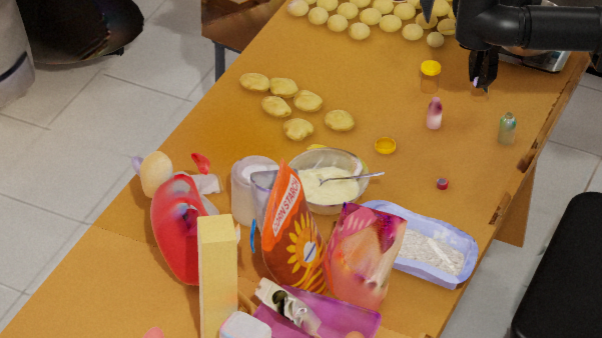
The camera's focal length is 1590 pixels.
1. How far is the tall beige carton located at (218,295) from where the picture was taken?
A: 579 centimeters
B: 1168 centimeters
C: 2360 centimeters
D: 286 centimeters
D
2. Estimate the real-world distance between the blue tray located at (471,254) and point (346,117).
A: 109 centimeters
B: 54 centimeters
B
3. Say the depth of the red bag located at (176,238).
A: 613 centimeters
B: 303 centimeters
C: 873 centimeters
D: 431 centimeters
B
